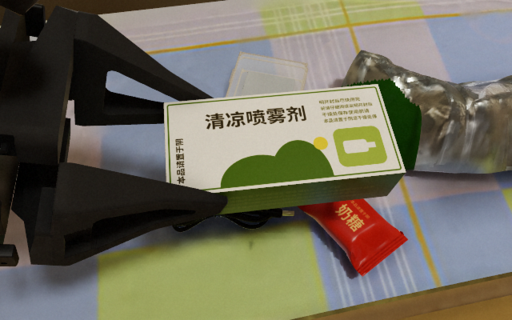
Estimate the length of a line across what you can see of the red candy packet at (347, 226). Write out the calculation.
Physical size ~ 3.4 cm
Endpoints: (333, 239), (371, 205)
Size in the image = sqrt((371 - 333)**2 + (239 - 205)**2) = 51 px
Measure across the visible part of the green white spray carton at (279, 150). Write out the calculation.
Physical size ~ 11.4 cm
Endpoints: (165, 160), (395, 140)
Size in the image = sqrt((395 - 165)**2 + (160 - 140)**2) = 231 px
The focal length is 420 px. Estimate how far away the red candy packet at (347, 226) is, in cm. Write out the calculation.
Depth = focal length * physical size / size in the image = 420 * 3.4 / 51 = 28.0 cm
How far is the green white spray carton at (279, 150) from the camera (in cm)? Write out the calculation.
Depth = focal length * physical size / size in the image = 420 * 11.4 / 231 = 20.7 cm
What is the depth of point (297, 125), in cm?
21.2
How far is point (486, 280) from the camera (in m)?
0.150
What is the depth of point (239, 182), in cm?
19.7
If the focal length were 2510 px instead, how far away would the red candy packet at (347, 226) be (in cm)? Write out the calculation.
Depth = focal length * physical size / size in the image = 2510 * 3.4 / 51 = 167.3 cm
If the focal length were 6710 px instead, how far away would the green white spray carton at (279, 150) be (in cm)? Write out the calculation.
Depth = focal length * physical size / size in the image = 6710 * 11.4 / 231 = 331.1 cm
